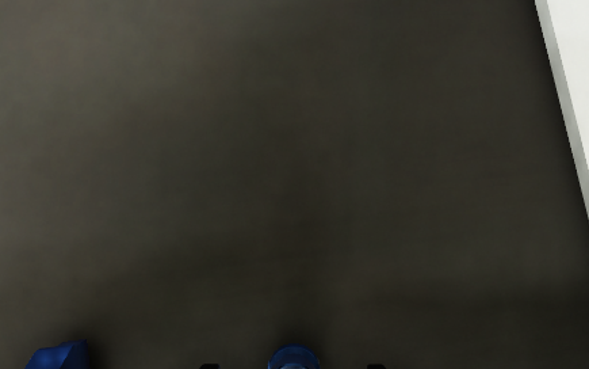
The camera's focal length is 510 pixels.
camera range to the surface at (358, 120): 14 centimeters
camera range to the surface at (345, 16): 14 centimeters
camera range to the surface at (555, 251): 14 centimeters
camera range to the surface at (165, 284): 14 centimeters
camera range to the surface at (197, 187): 14 centimeters
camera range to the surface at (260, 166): 14 centimeters
